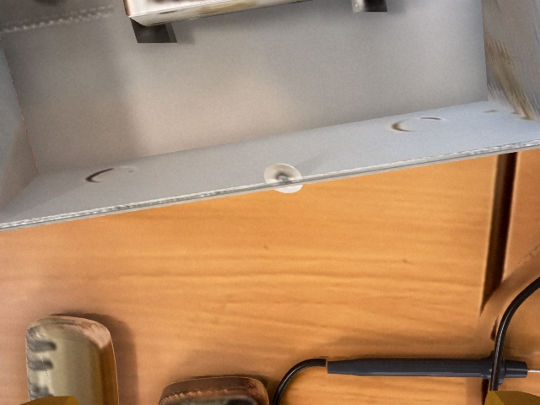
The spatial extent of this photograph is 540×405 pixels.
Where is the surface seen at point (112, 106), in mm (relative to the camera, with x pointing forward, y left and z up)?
(276, 71, 43)

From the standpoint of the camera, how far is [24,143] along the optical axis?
10.76 inches

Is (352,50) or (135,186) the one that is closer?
(135,186)

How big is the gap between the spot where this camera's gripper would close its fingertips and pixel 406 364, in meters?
0.228

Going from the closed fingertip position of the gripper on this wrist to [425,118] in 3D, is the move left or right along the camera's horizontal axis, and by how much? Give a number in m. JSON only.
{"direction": "right", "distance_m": 0.065}

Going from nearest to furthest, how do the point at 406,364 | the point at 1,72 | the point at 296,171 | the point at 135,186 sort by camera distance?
the point at 296,171 → the point at 135,186 → the point at 1,72 → the point at 406,364

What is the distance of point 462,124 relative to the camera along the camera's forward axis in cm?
24.4

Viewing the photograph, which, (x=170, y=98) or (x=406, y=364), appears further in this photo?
(x=406, y=364)

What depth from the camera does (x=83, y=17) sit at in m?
0.266

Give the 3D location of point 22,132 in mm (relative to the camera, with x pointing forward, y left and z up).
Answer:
(273, 111, 32)

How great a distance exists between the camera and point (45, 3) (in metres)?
0.264

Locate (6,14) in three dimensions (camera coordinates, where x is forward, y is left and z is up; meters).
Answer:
(0.265, 0.115, 0.082)

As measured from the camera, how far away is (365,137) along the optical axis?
248 mm

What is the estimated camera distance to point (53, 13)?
0.870ft

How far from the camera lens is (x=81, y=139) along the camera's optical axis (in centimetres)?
28.0

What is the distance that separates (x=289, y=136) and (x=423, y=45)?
0.233 feet

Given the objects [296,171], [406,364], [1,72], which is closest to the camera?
[296,171]

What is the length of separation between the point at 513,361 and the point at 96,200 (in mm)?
223

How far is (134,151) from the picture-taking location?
0.282 metres

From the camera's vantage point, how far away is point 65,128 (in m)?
0.279

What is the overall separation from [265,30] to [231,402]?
17.8 centimetres

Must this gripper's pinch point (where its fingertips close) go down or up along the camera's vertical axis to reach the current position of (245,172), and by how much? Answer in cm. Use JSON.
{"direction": "up", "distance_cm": 4.4}

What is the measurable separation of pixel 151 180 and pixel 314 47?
0.094m

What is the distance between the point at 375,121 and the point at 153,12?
0.374 feet

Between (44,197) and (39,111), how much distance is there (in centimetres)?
5.4

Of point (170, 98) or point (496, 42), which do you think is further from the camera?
point (170, 98)

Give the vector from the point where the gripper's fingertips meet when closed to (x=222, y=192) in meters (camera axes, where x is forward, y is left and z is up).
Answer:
(0.115, 0.018, 0.036)
